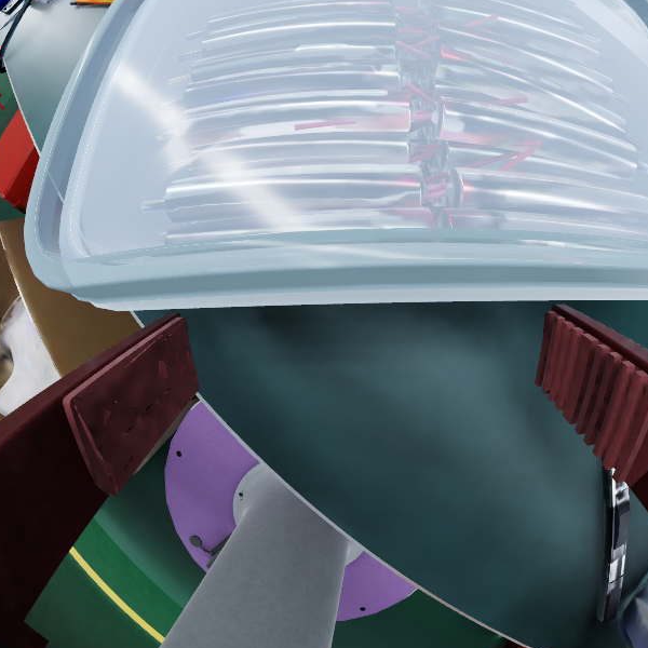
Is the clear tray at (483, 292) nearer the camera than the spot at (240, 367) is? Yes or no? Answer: Yes
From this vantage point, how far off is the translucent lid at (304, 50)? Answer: 56 mm
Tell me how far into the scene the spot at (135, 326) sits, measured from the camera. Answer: 634 mm
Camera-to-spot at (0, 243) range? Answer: 550 mm
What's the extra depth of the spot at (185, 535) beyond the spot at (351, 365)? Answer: 461 mm
